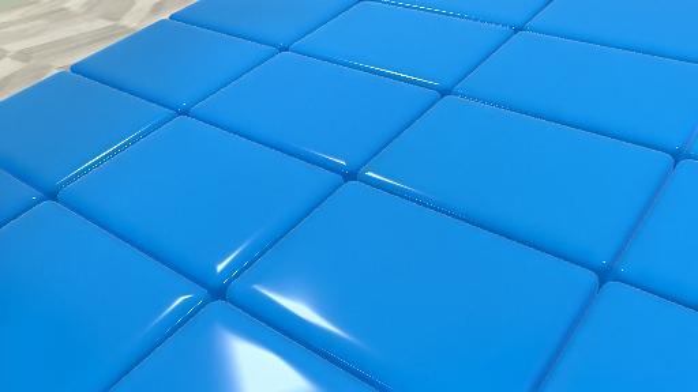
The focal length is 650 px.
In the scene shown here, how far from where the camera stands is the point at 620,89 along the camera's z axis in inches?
5.65

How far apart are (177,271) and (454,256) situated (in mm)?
49

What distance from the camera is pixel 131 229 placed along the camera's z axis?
0.409ft

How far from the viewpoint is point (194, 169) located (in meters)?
0.138

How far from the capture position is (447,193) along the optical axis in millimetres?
122

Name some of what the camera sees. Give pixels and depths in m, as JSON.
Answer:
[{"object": "blue tile", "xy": [271, 110], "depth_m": 0.153}]

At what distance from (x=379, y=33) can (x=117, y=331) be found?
10.9cm

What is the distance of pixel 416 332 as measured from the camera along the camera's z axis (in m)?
0.098

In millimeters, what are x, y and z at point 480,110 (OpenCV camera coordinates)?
(29, -19, 143)

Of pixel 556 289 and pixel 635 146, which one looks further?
pixel 635 146

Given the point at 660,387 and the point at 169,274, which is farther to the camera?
the point at 169,274

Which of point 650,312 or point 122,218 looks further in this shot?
point 122,218

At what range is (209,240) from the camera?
4.70 inches

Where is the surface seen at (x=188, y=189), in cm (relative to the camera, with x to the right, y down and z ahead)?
(-3.2, -0.1, 13.2)

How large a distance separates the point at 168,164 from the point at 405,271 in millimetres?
61

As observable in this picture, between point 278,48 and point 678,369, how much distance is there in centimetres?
13.0

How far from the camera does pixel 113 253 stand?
11.9 centimetres

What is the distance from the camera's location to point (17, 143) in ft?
0.506
